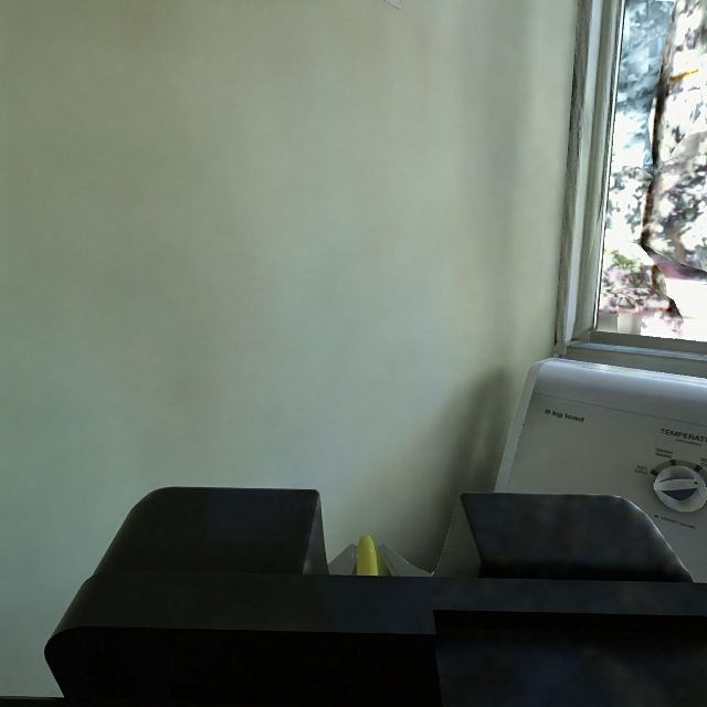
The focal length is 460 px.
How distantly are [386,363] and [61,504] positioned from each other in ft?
0.93

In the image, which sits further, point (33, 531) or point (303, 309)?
point (303, 309)

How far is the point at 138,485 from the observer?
0.30 m

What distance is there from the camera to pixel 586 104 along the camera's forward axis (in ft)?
2.19

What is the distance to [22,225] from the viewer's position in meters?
0.24

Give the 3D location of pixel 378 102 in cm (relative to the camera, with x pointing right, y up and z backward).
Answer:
(2.2, 21.8, -40.2)

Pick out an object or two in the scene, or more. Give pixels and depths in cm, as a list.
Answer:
- small washer knob [669, 494]: 40.3 cm

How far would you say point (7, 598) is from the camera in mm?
254

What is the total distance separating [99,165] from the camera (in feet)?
0.85

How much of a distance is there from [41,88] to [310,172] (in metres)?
0.18

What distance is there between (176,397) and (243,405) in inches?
2.08

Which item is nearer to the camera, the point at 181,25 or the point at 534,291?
the point at 181,25

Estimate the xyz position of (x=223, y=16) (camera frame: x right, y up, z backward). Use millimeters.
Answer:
(-83, 216, -298)

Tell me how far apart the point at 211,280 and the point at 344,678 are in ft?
0.98

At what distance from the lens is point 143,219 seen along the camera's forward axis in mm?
279

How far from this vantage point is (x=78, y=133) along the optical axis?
250 millimetres

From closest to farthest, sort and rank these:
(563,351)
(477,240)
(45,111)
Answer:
(45,111) → (477,240) → (563,351)

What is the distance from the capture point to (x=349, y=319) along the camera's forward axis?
1.347ft
